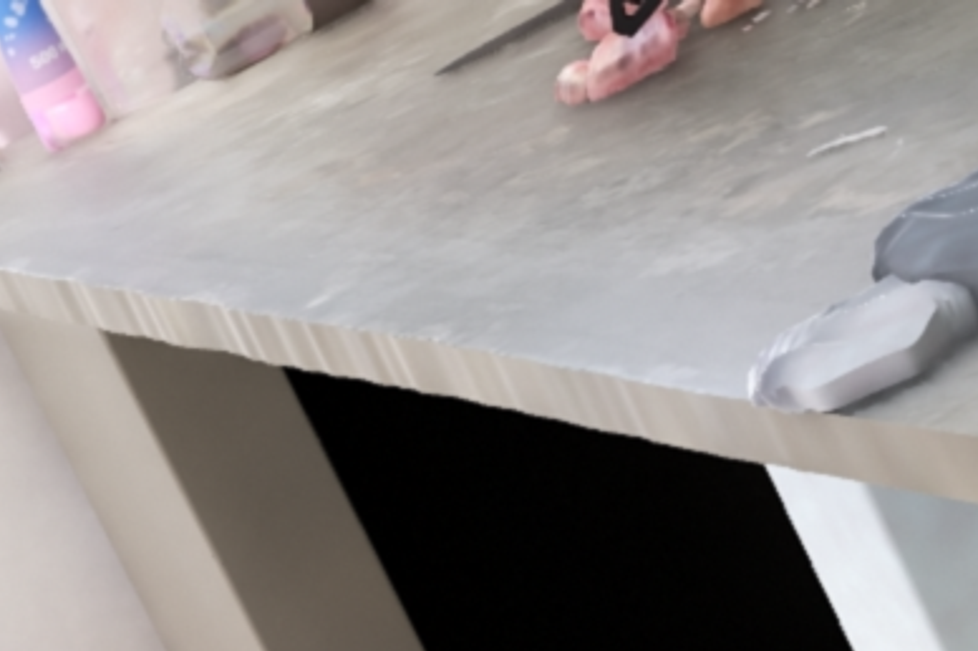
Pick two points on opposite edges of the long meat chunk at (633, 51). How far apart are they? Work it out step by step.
True size ≈ 7.2 cm
Edges: (584, 77), (677, 30)
Apparent size = √((677 - 584)² + (77 - 30)²) = 104 px
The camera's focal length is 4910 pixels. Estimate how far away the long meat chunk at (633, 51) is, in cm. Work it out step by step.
Distance from the camera = focal length · true size / apparent size = 4910 · 7.2 / 104 = 339.9 cm
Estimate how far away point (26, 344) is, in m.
4.40
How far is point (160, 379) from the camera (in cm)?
414.6
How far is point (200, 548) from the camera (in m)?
4.20
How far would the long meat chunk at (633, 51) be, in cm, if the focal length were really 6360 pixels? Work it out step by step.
Distance from the camera = focal length · true size / apparent size = 6360 · 7.2 / 104 = 440.3 cm
